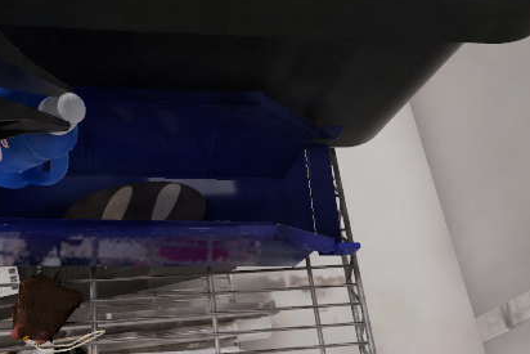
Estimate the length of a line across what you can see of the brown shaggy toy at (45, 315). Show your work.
True size: about 7.7 cm
Edge pixels: (11, 337), (82, 294)
Apparent size = sqrt((82 - 11)^2 + (337 - 294)^2) = 83 px
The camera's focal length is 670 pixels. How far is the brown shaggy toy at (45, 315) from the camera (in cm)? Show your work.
Depth = focal length * true size / apparent size = 670 * 7.7 / 83 = 62.2 cm
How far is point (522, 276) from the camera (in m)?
1.327
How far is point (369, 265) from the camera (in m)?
1.513
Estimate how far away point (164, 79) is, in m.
0.595
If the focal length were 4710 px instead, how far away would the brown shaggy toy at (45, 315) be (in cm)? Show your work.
Depth = focal length * true size / apparent size = 4710 * 7.7 / 83 = 437.0 cm
